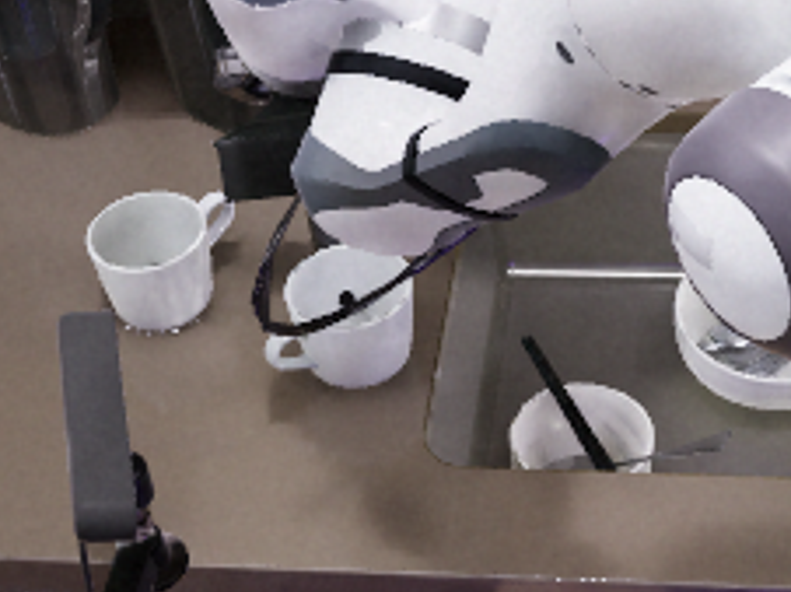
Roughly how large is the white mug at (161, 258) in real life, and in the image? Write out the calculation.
True size ≈ 10.8 cm
Edges: (161, 192), (161, 336)
Size in pixels = 336 - 192 = 144 px
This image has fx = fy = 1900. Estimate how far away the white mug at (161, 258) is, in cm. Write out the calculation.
Depth = focal length × true size / size in pixels = 1900 × 10.8 / 144 = 142.5 cm
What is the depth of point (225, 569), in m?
1.262
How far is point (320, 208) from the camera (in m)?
1.025
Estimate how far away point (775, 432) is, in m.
1.565
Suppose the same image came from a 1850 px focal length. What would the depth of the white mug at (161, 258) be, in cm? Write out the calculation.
Depth = focal length × true size / size in pixels = 1850 × 10.8 / 144 = 138.8 cm
